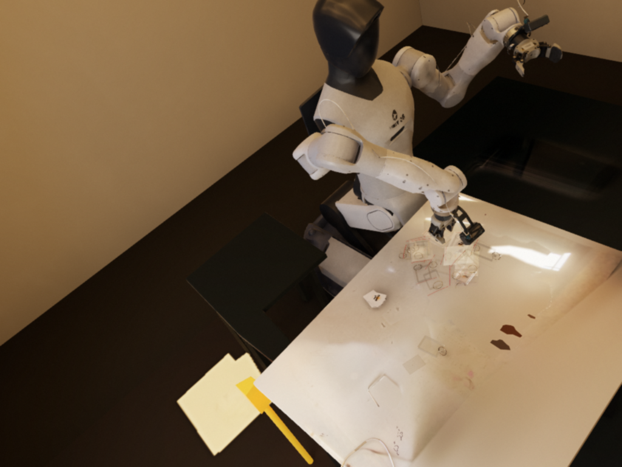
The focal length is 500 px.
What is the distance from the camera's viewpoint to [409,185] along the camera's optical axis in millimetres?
1340

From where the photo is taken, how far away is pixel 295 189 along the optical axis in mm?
3229

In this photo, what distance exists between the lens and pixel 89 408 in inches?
99.93

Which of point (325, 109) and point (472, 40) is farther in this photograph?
point (472, 40)

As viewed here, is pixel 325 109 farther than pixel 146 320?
No

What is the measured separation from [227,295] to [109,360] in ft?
3.796

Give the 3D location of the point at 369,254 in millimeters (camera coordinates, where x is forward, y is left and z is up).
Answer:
(2283, -265, -95)

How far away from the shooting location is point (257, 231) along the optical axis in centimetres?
216.6

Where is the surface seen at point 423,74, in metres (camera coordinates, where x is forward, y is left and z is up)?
(1.699, -0.379, 0.535)

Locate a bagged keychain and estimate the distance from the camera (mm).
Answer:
[458, 282], 1503 mm

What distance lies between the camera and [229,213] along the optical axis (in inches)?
128.55

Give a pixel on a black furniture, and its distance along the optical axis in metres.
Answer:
(237,286), 1.983 metres

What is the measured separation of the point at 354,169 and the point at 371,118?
1.048 ft

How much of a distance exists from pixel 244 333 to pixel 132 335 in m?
1.240

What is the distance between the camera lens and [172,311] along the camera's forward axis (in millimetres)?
2827

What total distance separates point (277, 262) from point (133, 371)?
1.164 metres

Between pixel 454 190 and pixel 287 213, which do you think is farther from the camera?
pixel 287 213

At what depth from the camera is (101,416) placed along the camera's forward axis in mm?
2488

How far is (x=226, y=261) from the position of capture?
209.9 cm
